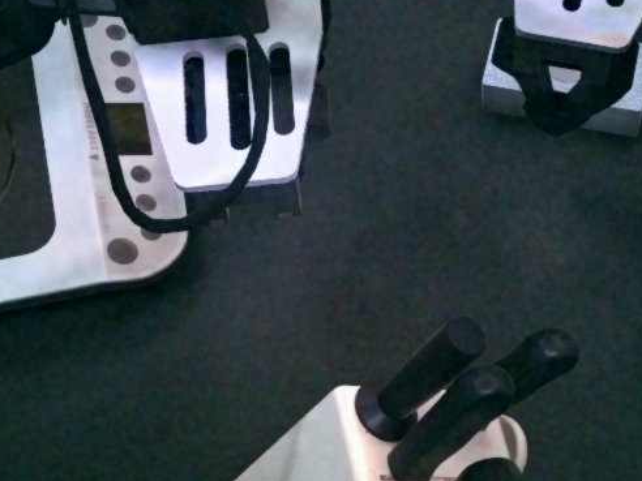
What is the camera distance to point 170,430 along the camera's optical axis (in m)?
0.78

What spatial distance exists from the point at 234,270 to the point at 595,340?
15.6cm

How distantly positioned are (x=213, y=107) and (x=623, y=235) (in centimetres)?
23.9

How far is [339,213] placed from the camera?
2.700ft

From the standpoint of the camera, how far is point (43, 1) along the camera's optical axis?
0.64 m

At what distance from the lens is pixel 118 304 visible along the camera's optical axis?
0.81 metres

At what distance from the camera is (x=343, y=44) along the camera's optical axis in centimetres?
86.7

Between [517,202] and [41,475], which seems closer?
[41,475]

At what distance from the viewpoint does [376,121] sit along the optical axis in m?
0.84

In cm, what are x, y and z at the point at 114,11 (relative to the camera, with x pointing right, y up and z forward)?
(-7.0, 7.8, 64.4)

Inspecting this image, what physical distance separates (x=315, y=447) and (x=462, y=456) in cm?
5.0

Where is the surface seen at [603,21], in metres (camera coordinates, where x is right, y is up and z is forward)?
(0.102, 0.079, 0.682)

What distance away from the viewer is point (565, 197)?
32.32 inches

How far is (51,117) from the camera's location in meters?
0.81

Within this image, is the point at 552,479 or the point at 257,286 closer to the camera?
the point at 552,479

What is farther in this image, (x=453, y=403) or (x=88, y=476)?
(x=88, y=476)

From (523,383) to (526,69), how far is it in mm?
134
